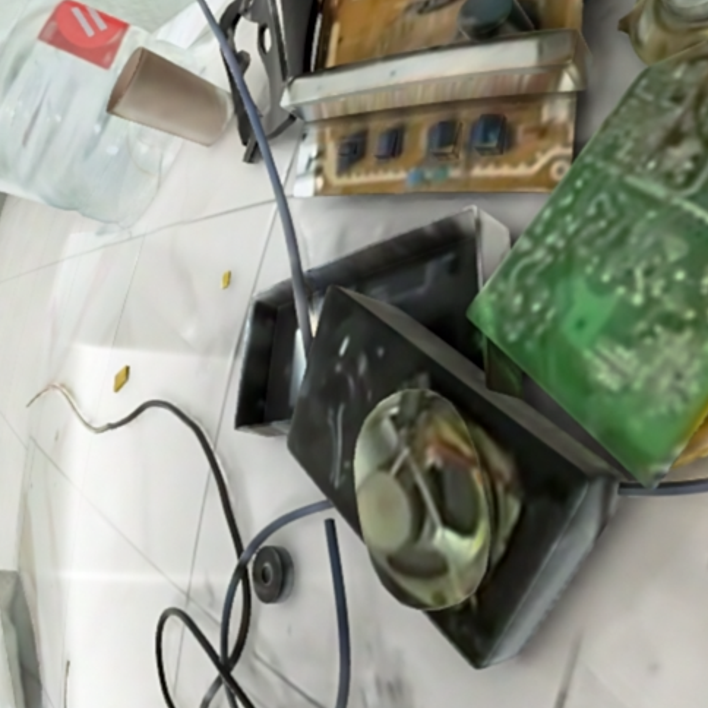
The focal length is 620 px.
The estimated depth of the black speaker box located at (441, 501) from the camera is 0.219 m.
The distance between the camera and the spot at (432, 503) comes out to 0.220 m.
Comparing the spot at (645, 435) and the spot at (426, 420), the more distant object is the spot at (426, 420).
